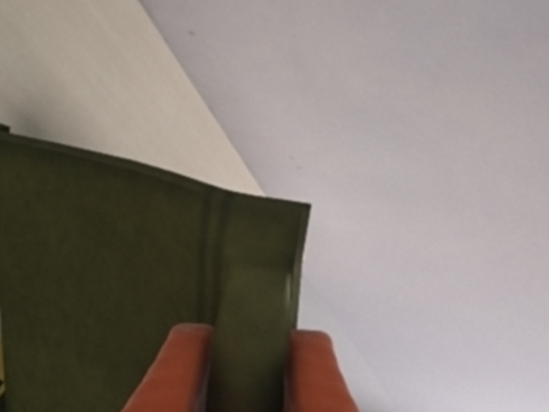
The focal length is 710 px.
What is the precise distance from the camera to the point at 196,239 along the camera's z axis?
0.127m

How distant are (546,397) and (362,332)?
1.229ft

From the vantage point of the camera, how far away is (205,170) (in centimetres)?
78.3

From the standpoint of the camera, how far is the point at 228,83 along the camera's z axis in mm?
692

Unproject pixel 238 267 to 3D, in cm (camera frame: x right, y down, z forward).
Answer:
(-0.6, 1.0, 11.6)

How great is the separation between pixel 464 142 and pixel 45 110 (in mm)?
353

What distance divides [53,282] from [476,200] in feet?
2.023

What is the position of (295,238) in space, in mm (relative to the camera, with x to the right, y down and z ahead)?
(4, 5, 118)

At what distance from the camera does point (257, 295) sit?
111 mm

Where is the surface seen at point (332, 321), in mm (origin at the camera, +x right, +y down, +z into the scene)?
(121, 240, 1485)

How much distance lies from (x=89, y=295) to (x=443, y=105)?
1.562 ft

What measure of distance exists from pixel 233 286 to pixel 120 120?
53.8 cm

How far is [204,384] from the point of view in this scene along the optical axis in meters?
0.105

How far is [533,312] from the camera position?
96.2 cm

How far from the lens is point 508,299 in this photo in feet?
3.131

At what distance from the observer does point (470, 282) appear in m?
0.948

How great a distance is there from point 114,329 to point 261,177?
73.8 cm

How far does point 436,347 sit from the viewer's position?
134.7 centimetres
